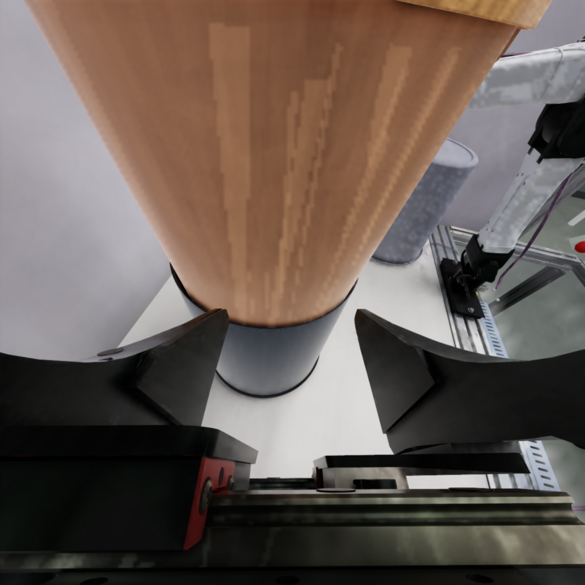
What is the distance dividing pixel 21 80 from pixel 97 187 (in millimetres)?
135

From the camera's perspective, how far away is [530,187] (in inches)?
15.44

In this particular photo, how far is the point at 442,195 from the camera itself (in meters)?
0.507

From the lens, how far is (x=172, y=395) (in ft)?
0.284

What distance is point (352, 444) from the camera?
1.261ft

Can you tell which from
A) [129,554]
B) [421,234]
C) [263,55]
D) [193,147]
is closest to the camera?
[129,554]

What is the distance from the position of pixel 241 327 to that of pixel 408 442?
148mm

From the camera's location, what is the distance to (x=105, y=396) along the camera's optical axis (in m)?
0.061

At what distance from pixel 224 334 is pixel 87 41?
0.436 feet

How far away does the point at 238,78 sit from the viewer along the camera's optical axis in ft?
0.211

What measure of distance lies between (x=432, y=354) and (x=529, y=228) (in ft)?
3.351

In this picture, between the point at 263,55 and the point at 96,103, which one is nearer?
the point at 263,55

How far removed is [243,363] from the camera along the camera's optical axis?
0.915 ft

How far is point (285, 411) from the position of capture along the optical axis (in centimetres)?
40.3

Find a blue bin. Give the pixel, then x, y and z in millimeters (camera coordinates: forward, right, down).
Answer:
[266,355], at (252, -30, 72)

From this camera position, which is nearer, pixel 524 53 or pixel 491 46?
pixel 491 46

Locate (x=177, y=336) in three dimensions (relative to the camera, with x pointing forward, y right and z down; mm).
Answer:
(94, -49, 19)

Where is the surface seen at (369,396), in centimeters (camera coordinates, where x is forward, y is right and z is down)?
(43.5, 15.3, 20.4)
